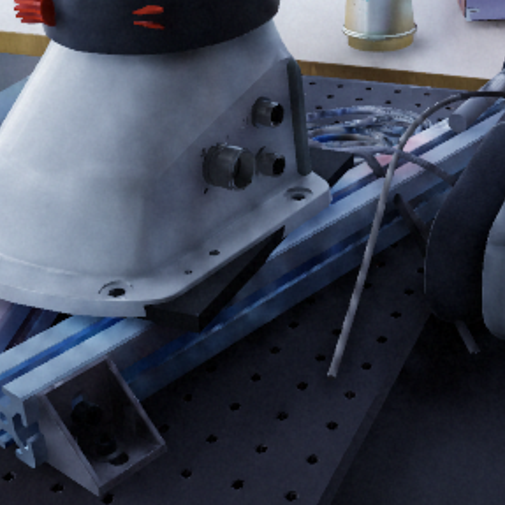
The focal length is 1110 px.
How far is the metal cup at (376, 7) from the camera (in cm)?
106.0
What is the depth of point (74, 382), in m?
0.499
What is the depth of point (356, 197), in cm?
65.0
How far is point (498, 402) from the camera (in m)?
0.558
